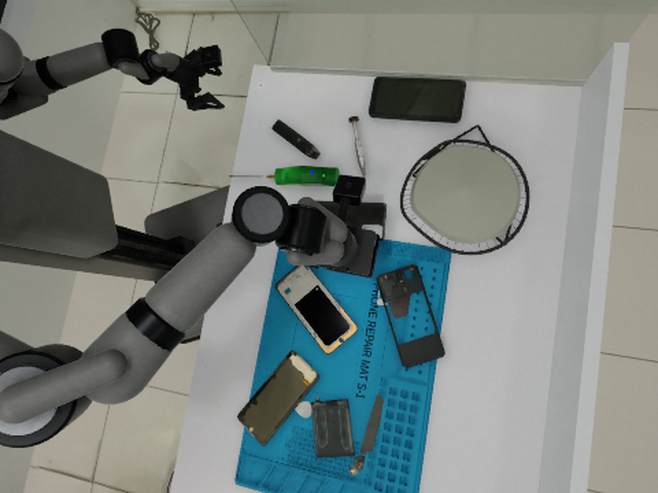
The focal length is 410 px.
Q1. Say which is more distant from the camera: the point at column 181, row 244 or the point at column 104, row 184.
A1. The point at column 181, row 244.

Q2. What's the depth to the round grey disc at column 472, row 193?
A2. 22.9 inches.

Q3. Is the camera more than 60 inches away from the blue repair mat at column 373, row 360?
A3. No.

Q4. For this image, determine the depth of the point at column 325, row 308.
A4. 28.0 inches.

